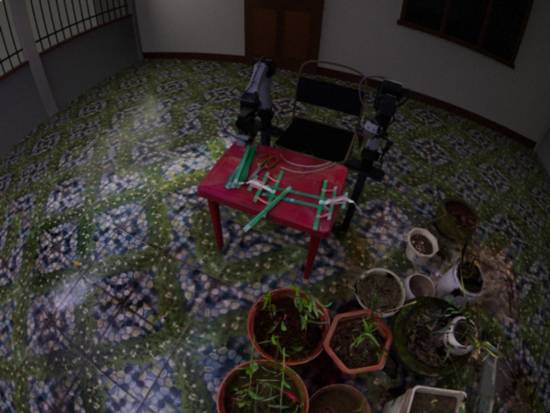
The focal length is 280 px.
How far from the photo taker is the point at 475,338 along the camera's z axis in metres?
0.801

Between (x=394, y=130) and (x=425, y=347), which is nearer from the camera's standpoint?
(x=425, y=347)

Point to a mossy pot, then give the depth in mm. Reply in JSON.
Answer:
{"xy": [456, 221], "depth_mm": 1610}

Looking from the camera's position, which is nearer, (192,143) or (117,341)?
(117,341)

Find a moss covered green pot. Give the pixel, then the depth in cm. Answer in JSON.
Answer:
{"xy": [427, 361], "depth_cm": 95.7}

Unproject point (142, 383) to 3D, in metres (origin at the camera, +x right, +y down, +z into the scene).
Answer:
(-0.658, 0.879, 1.067)

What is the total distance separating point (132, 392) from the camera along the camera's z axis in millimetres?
1024

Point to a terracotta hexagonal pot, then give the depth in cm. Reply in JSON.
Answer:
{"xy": [370, 343], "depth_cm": 103.5}

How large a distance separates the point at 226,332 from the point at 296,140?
4.101ft

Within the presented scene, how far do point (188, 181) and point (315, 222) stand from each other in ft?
4.007

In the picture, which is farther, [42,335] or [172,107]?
[172,107]

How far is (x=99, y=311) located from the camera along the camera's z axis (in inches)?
50.99

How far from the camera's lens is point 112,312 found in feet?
4.267

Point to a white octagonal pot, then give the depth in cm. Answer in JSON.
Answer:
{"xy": [427, 247], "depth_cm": 153.1}

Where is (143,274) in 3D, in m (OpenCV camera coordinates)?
(-0.782, 0.407, 1.480)

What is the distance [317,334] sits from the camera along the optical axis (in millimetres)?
1107

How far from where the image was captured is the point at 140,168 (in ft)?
6.868

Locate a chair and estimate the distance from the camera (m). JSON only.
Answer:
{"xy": [296, 138], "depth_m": 1.819}

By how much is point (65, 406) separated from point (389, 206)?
243.4cm

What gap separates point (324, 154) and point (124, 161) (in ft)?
5.569

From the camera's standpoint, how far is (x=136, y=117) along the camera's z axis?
2670mm

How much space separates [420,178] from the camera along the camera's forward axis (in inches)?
84.22
